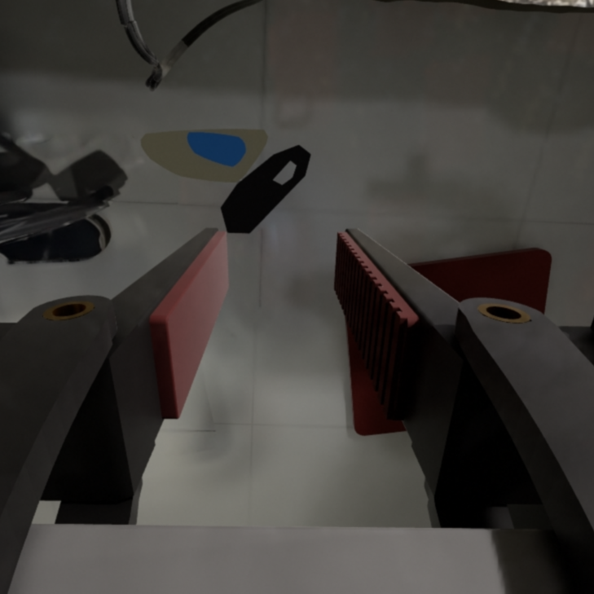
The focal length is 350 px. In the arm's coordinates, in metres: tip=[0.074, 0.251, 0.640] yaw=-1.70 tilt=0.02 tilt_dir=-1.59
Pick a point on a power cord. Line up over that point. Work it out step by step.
Power cord: at (138, 46)
Going straight down, the gripper lands at: (272, 172)
Gap right in the picture ≈ -0.085 m
Gap up in the picture ≈ 0.099 m
Picture right, in the arm's axes = (cos(yaw), sin(yaw)) = (cos(-1.70), sin(-1.70)) = (-0.129, -0.992)
Picture up, in the arm's axes = (-sin(yaw), cos(yaw)) = (0.992, -0.129)
Move = gap right · picture right + gap up · picture up = -0.085 · (-0.129, -0.992) + 0.099 · (0.992, -0.129) = (0.109, 0.072) m
New position = tip + move = (0.074, 0.251) + (0.109, 0.072) = (0.183, 0.323) m
Length of the move = √(0.109² + 0.072²) = 0.131 m
Lined up already (within 0.02 m)? 0.131 ≥ 0.02, so no
